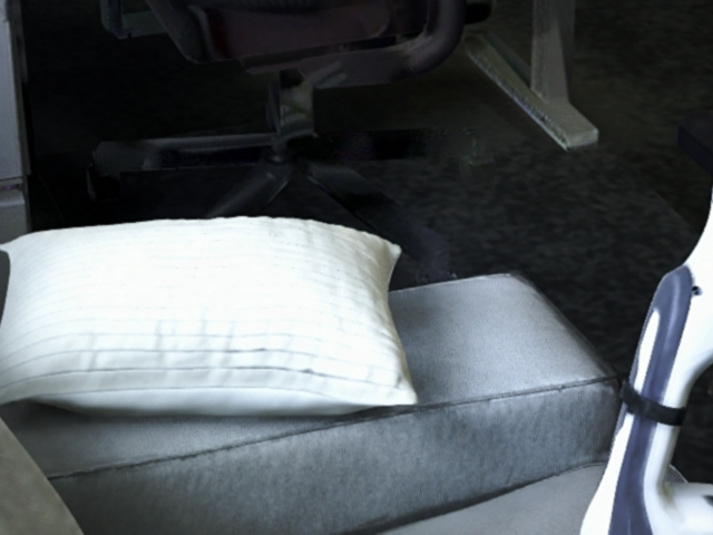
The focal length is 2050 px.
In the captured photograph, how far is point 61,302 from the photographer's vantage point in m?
1.973

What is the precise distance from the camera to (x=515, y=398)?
206.0 cm

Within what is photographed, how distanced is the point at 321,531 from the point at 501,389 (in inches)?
9.04

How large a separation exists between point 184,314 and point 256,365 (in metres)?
0.084

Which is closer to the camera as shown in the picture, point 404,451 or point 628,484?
point 628,484

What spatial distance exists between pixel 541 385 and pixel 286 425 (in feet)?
0.875

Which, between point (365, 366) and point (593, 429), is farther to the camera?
point (593, 429)

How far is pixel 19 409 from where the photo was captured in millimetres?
2002

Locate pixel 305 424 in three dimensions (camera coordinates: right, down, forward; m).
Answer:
(-0.050, 0.153, 2.008)

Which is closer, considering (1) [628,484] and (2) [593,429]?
(1) [628,484]

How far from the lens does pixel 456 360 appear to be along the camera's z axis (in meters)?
2.100

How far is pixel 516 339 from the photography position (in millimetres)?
2142

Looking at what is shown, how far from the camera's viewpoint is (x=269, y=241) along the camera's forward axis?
203.5cm

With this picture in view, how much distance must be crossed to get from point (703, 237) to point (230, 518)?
0.688m

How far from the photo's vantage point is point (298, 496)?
6.601ft

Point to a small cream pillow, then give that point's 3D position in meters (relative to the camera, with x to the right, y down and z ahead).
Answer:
[344, 350], at (-0.011, 0.079, 1.954)

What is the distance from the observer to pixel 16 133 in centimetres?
275.5

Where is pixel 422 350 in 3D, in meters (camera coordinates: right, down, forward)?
(0.068, 0.086, 2.115)
